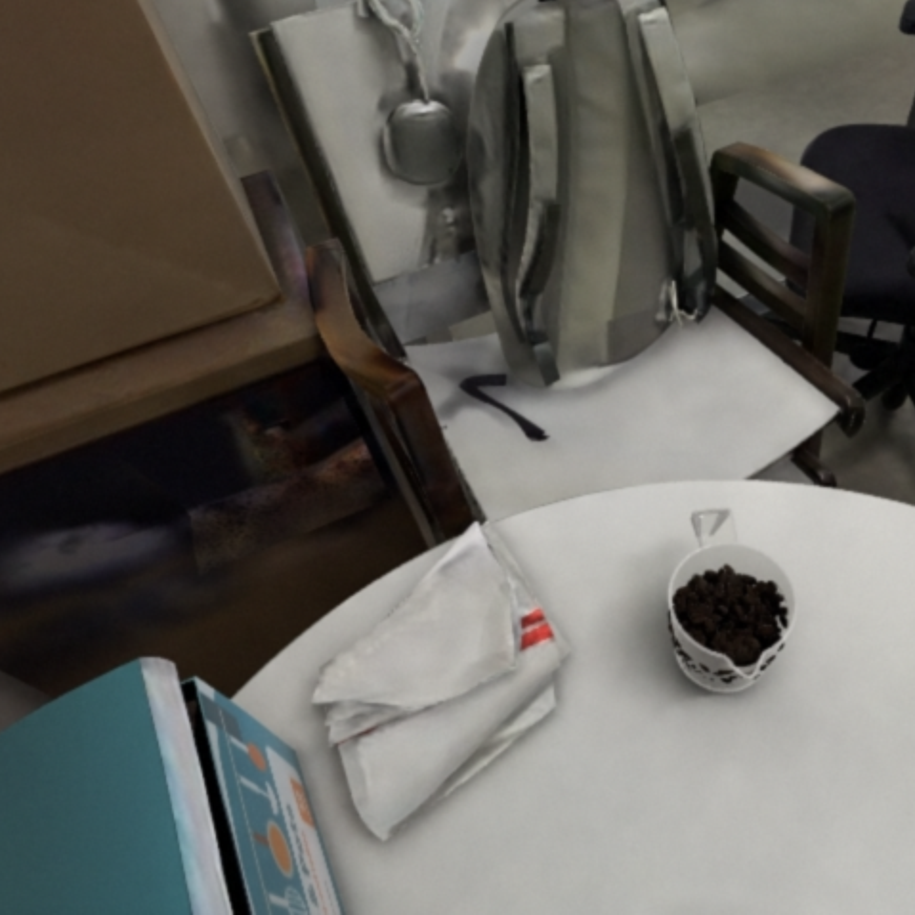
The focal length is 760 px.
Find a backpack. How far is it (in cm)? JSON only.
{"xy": [547, 90], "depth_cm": 74.4}
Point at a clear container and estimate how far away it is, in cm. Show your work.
Location: (719, 528)
Edge pixels: (704, 687), (750, 546)
Span in the image = √((750 − 704)² + (687 − 546)²) = 148 px
Actual span ≈ 10.4 cm
Depth = focal length × actual span ÷ span in the image = 760 × 10.4 ÷ 148 = 53.4 cm
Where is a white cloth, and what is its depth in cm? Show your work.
Location: (373, 686)
Edge pixels: (335, 744), (509, 580)
Span in the image = √((509 − 335)² + (744 − 580)²) = 239 px
Actual span ≈ 15.7 cm
Depth = focal length × actual span ÷ span in the image = 760 × 15.7 ÷ 239 = 49.9 cm
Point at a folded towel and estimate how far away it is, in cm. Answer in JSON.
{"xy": [384, 784], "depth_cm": 49.6}
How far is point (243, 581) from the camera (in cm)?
101.2
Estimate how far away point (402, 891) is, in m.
0.485
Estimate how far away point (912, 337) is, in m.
1.416
